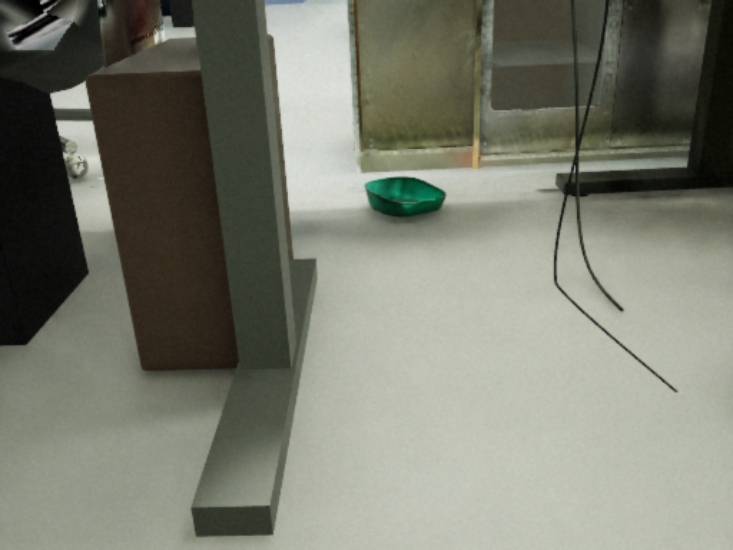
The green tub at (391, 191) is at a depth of 1.5 m.
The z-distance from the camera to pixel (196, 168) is 0.8 m.
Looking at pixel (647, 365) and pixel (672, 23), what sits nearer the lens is pixel (647, 365).
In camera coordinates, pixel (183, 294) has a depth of 0.9 m.
